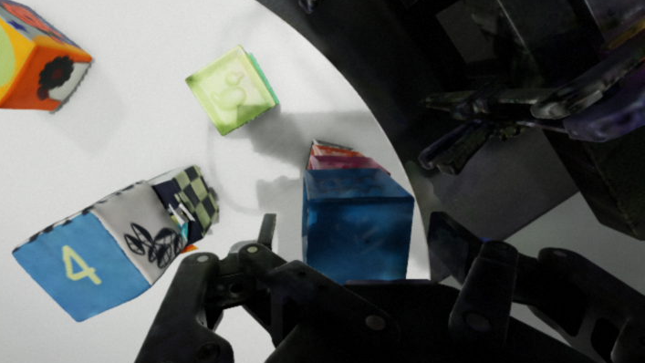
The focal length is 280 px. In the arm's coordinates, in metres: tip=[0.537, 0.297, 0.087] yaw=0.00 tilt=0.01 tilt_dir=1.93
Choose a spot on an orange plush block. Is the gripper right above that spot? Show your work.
Orange plush block: pixel (19, 54)
Spot straight below the gripper: (342, 203)
Gap right in the image ≈ -0.274 m
Gap up in the image ≈ 0.111 m
Image right, in the arm's axes = (cos(yaw), sin(yaw)) = (cos(0.00), sin(0.00)) = (1.000, 0.000)
Image up, in the arm's axes = (-sin(yaw), cos(yaw)) = (0.000, 1.000)
Move = gap right × image right + gap up × image up = -0.274 × (1.000, 0.000) + 0.111 × (0.000, 1.000) = (-0.274, 0.111) m
New position = tip + move = (0.537, 0.297) + (-0.274, 0.111) = (0.263, 0.408) m
Length of the move = √((-0.274)² + 0.111²) = 0.296 m
Lined up (within 0.02 m)? 0.296 ≥ 0.02, so no
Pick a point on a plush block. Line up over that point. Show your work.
Plush block: pixel (100, 261)
Spot straight below the gripper: (342, 203)
Gap right in the image ≈ -0.181 m
Gap up in the image ≈ -0.047 m
Image right, in the arm's axes = (cos(yaw), sin(yaw)) = (cos(0.00), sin(0.00)) = (1.000, 0.000)
Image up, in the arm's axes = (-sin(yaw), cos(yaw)) = (0.000, 1.000)
Move = gap right × image right + gap up × image up = -0.181 × (1.000, 0.000) + (-0.047) × (0.000, 1.000) = (-0.181, -0.047) m
New position = tip + move = (0.537, 0.297) + (-0.181, -0.047) = (0.356, 0.250) m
Length of the move = √((-0.181)² + (-0.047)²) = 0.187 m
Lined up to begin with (within 0.02 m)? 0.187 ≥ 0.02, so no
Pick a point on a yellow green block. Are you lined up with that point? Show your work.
Yellow green block: pixel (223, 96)
Spot straight below the gripper: (342, 203)
Gap right in the image ≈ -0.091 m
Gap up in the image ≈ 0.073 m
Image right, in the arm's axes = (cos(yaw), sin(yaw)) = (cos(0.00), sin(0.00)) = (1.000, 0.000)
Image up, in the arm's axes = (-sin(yaw), cos(yaw)) = (0.000, 1.000)
Move = gap right × image right + gap up × image up = -0.091 × (1.000, 0.000) + 0.073 × (0.000, 1.000) = (-0.091, 0.073) m
New position = tip + move = (0.537, 0.297) + (-0.091, 0.073) = (0.446, 0.370) m
Length of the move = √((-0.091)² + 0.073²) = 0.117 m
Lined up (within 0.02 m)? 0.117 ≥ 0.02, so no
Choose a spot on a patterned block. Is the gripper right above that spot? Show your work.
Patterned block: pixel (190, 188)
Spot straight below the gripper: (342, 203)
Gap right in the image ≈ -0.150 m
Gap up in the image ≈ -0.025 m, ignoring height (the point only appears above the landing spot because of the viewpoint)
Image right, in the arm's axes = (cos(yaw), sin(yaw)) = (cos(0.00), sin(0.00)) = (1.000, 0.000)
Image up, in the arm's axes = (-sin(yaw), cos(yaw)) = (0.000, 1.000)
Move = gap right × image right + gap up × image up = -0.150 × (1.000, 0.000) + (-0.025) × (0.000, 1.000) = (-0.150, -0.025) m
New position = tip + move = (0.537, 0.297) + (-0.150, -0.025) = (0.387, 0.272) m
Length of the move = √((-0.150)² + (-0.025)²) = 0.152 m
Lined up (within 0.02 m)? 0.152 ≥ 0.02, so no
